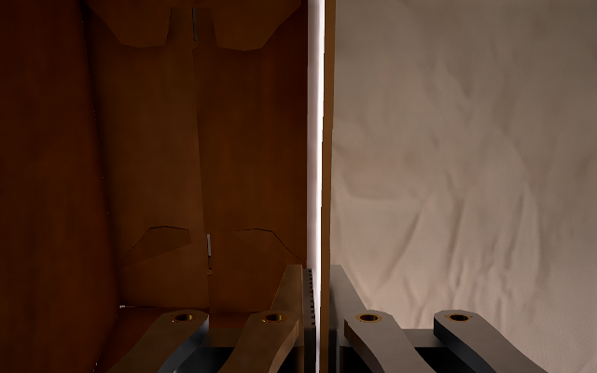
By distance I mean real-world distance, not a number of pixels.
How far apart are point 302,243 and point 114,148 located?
4.03 inches

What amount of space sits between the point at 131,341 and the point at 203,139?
0.347 feet

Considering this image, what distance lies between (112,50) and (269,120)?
76 millimetres

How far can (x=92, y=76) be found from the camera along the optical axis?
0.296m

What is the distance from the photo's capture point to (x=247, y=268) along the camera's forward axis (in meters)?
0.334

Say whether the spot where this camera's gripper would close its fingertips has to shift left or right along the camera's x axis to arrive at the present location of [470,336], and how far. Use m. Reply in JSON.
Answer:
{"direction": "right", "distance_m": 0.031}

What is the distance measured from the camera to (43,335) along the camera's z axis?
242 millimetres

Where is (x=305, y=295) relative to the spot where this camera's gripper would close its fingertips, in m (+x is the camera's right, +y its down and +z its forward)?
(-0.003, -0.007, -0.027)

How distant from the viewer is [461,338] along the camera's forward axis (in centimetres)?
13.5

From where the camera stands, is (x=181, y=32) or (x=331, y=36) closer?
(x=331, y=36)

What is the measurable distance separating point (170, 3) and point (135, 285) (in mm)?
145

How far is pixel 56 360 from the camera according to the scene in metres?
0.255

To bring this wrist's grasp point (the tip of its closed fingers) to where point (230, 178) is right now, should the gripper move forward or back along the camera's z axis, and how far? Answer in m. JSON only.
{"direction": "forward", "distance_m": 0.106}

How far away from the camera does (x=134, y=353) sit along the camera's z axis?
0.127m

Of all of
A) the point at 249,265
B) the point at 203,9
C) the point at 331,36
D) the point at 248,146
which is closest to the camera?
the point at 331,36

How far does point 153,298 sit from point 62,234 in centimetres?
9.3

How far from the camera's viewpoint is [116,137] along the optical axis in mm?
307

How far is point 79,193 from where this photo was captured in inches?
11.10

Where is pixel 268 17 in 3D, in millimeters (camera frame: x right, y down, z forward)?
(-13, -73, 282)

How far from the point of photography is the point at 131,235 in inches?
12.91

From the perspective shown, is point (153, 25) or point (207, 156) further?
point (207, 156)

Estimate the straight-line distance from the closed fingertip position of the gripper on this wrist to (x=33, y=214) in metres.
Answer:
0.105

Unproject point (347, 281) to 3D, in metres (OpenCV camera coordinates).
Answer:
(0.014, 0.027, 0.191)

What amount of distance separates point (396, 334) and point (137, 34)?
0.647 feet

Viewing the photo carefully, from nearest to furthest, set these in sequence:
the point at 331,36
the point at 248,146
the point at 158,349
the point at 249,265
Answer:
the point at 331,36 < the point at 158,349 < the point at 248,146 < the point at 249,265

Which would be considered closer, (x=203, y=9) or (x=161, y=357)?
(x=161, y=357)

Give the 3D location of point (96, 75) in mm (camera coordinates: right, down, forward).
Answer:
(-91, -50, 295)
